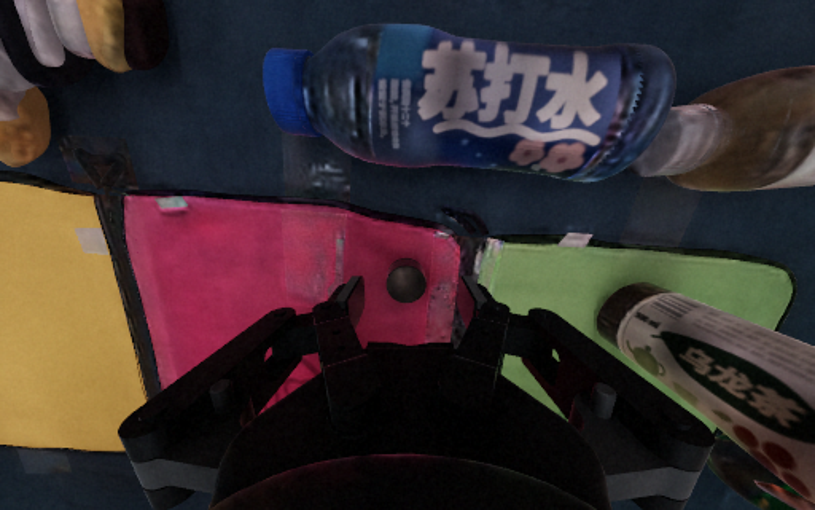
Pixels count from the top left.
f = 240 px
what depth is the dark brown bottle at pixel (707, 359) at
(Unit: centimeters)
14.1 cm

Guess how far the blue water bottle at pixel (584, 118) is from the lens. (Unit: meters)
0.119 m

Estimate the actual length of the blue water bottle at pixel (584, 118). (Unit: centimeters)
18.0 cm

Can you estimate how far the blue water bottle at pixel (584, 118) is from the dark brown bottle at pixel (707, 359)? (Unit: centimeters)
15.7 cm

